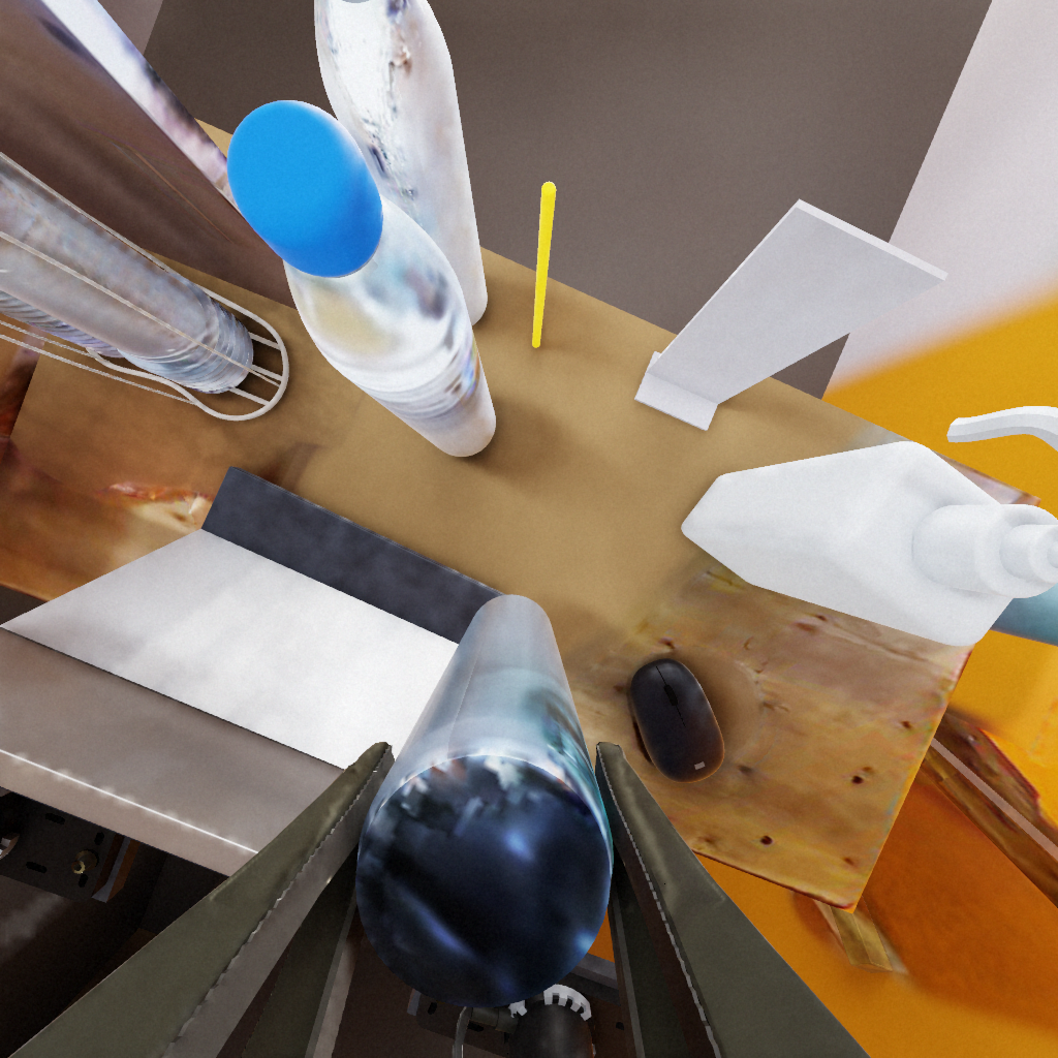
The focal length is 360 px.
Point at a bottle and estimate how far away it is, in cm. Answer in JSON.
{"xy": [406, 328], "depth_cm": 10.8}
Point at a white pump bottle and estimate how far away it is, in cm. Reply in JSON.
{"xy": [862, 529], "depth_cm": 14.6}
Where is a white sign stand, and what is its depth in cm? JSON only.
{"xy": [779, 299], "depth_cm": 17.2}
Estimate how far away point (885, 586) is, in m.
0.149
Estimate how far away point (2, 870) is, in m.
0.270
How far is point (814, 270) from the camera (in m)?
0.152
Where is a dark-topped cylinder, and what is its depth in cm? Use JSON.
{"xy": [523, 647], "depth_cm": 11.2}
